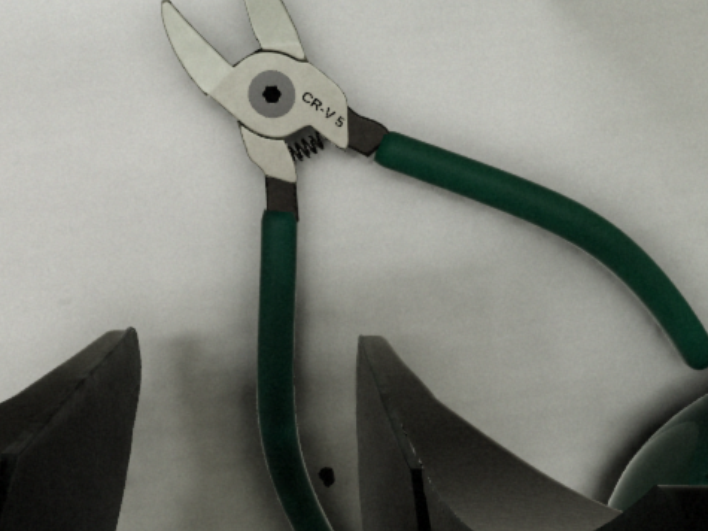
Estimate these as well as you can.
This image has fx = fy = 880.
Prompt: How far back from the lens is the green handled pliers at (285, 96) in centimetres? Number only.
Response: 15.9

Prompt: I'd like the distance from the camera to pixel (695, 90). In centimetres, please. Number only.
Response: 17.3

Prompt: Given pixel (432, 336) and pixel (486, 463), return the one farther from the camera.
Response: pixel (432, 336)

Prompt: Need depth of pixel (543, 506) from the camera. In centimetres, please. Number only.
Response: 7.6

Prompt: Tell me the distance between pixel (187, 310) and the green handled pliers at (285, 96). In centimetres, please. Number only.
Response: 4.6

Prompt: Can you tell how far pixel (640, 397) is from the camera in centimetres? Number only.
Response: 18.3

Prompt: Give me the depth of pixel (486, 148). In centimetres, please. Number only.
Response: 17.2

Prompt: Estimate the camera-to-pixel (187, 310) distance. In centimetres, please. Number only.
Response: 17.2

